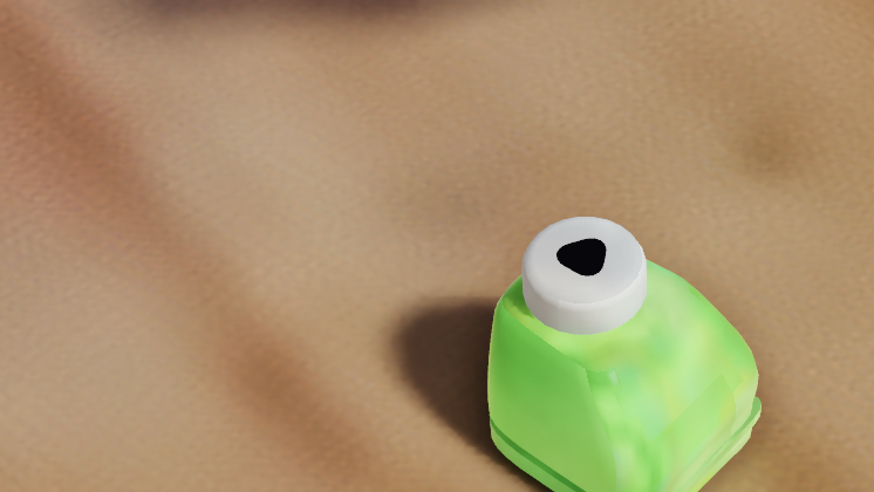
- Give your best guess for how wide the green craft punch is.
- Around 37 mm
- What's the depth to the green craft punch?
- Around 418 mm
